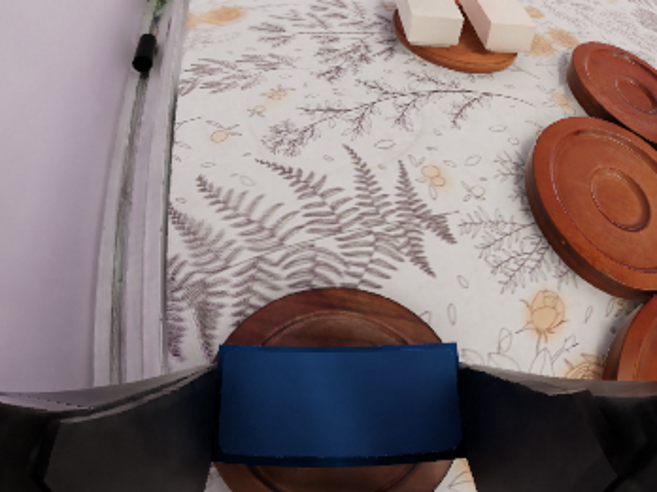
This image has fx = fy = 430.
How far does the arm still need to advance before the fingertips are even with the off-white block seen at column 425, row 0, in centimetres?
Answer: about 19.1 centimetres
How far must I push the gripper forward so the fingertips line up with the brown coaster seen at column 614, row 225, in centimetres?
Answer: about 7.3 centimetres
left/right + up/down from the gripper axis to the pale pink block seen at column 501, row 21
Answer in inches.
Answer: 4.1 inches to the right / 3.2 inches up
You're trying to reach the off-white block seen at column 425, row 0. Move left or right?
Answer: right
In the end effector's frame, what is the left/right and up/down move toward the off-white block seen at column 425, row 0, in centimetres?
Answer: 6.0 centimetres to the right / 8.9 centimetres up
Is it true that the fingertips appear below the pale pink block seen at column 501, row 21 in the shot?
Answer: yes
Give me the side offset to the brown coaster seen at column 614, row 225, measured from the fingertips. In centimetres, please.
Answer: 13.7 centimetres to the right
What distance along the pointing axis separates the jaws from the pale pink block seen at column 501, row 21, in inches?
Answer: about 7.0 inches
